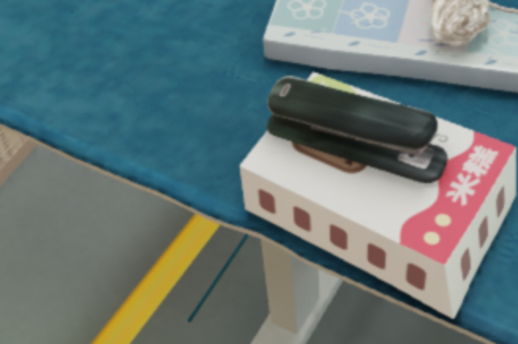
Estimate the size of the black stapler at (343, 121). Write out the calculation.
True size ≈ 13.0 cm
Edge pixels: (268, 98), (446, 154)
Size in pixels = √((446 - 268)² + (154 - 98)²) = 187 px
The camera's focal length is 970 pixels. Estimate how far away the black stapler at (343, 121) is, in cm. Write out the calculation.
Depth = focal length × true size / size in pixels = 970 × 13.0 / 187 = 67.4 cm
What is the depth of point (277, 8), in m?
0.858
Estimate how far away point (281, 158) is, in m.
0.699
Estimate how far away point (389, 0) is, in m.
0.853
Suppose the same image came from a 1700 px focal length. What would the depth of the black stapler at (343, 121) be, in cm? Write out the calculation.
Depth = focal length × true size / size in pixels = 1700 × 13.0 / 187 = 118.2 cm
